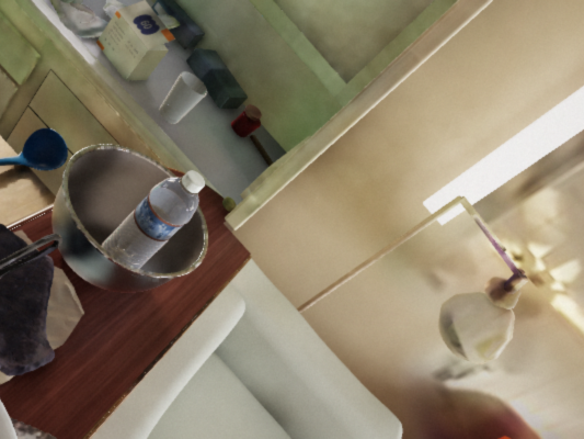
<question>Distance of the clear plastic water bottle @ <155, 210> from the lens in m?</question>
<answer>0.67 meters.</answer>
<question>what is distance between the crumpled whitish wrapper @ <71, 21> and the surface at <213, 18>
I need it in m.</question>
<answer>0.50 meters.</answer>
<question>In three-dimensional space, how far apart are the clear plastic water bottle @ <155, 210> and the surface at <237, 167> in m?</question>
<answer>0.85 meters.</answer>
<question>How far away from the viewer does the crumpled whitish wrapper @ <71, 21> sit in m?</question>
<answer>1.33 meters.</answer>
<question>the surface at <156, 170> vs the dark box @ <209, 72>, which is further away</question>
<answer>The dark box @ <209, 72>.</answer>
<question>What's the z-distance of the surface at <237, 167> from the camera in m?</question>
<answer>1.51 meters.</answer>
<question>distance camera the surface at <213, 18>
I need it in m.</question>
<answer>1.70 meters.</answer>
